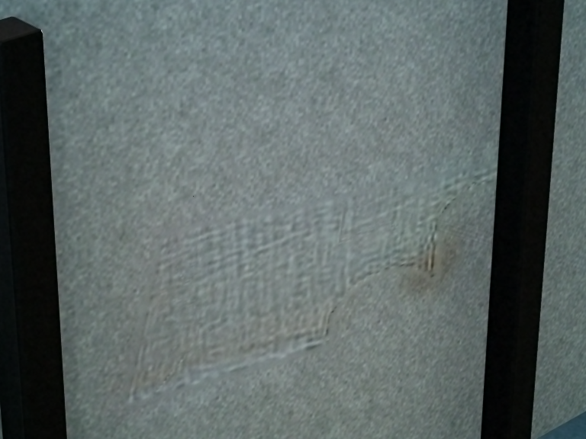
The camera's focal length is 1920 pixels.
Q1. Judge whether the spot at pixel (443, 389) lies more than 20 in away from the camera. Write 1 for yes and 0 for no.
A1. 1

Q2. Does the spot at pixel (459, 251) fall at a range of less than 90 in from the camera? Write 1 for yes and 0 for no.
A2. 1

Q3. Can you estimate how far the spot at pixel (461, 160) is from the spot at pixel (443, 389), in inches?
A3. 5.4 in

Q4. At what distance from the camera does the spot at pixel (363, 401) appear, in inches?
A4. 39.0 in

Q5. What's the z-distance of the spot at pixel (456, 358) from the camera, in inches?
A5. 40.7 in

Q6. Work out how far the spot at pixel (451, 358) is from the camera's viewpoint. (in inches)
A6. 40.6 in

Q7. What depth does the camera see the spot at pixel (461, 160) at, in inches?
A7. 38.4 in

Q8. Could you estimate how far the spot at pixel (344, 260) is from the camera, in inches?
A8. 37.0 in

